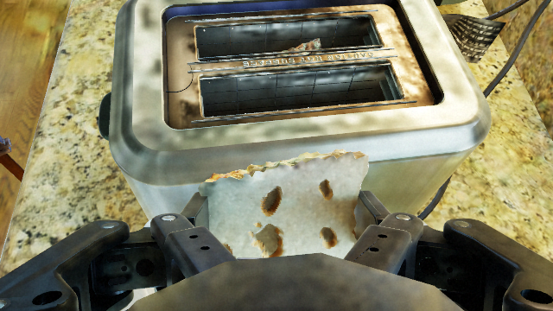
### what's the gap in depth from the point at (374, 177) to the power cord at (490, 88)
I need it in mm. Answer in JSON.
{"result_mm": 142}

### what's the gap in depth from the point at (223, 132) to the point at (530, 93)
I need it in mm. Answer in JSON.
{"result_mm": 291}

### If I drew a straight line from the point at (73, 48) to the power cord at (490, 88), how long would it be (mm)? Answer in JSON.
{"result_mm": 516}

### Tell me the distance from the viewpoint to the point at (12, 307). I need it in mm. Answer in JSON.
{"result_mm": 83}

### Please tell me whether the point at (72, 207) or the point at (73, 48) is farther from the camera. Answer in JSON.
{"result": "point at (73, 48)"}

### Please report the distance between the lens and the point at (97, 120). I need it in mm. Answer in JSON.
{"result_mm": 486}

